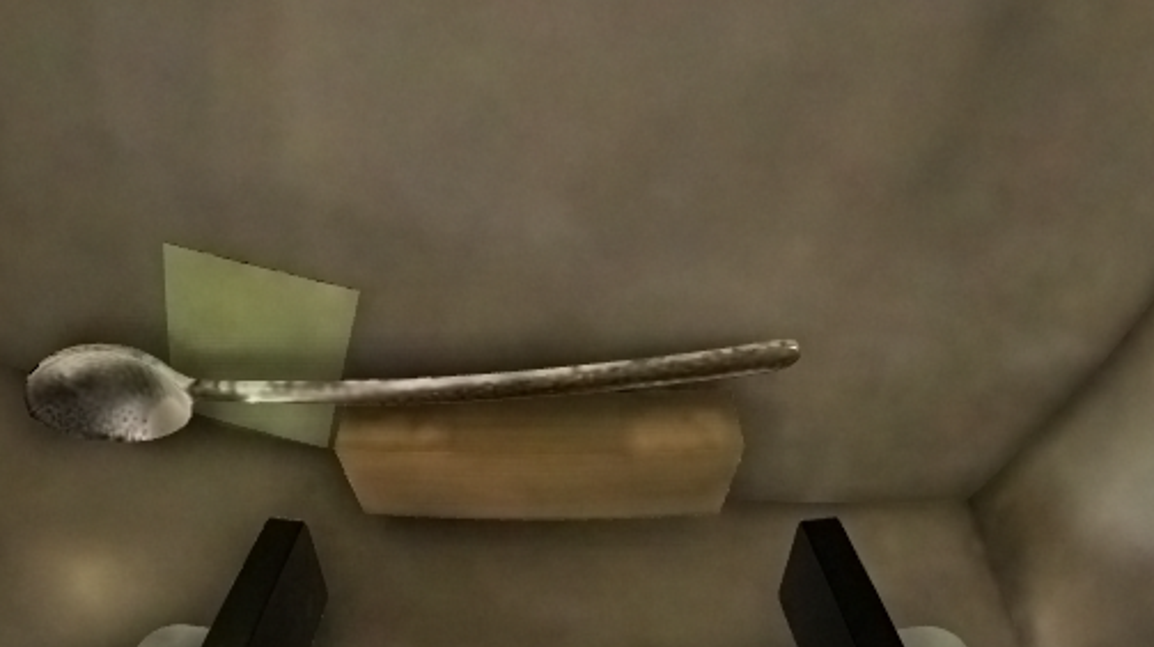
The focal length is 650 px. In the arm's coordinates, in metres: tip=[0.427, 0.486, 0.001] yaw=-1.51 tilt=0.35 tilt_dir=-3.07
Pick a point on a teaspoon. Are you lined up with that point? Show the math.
Teaspoon: pixel (92, 404)
Going straight down, the gripper lands at: (554, 499)
Gap right in the image ≈ -0.104 m
Gap up in the image ≈ 0.012 m
Image right, in the arm's axes = (cos(yaw), sin(yaw)) = (cos(-1.51), sin(-1.51)) = (0.061, -0.998)
Image up, in the arm's axes = (-sin(yaw), cos(yaw)) = (0.998, 0.061)
Move = gap right * image right + gap up * image up = -0.104 * (0.061, -0.998) + 0.012 * (0.998, 0.061) = (0.006, 0.105) m
Target = tip + move = (0.427, 0.486) + (0.006, 0.105) = (0.433, 0.591) m
Length of the move = sqrt(0.006^2 + 0.105^2) = 0.105 m
Lined up (within 0.02 m)? 0.105 >= 0.02, so no
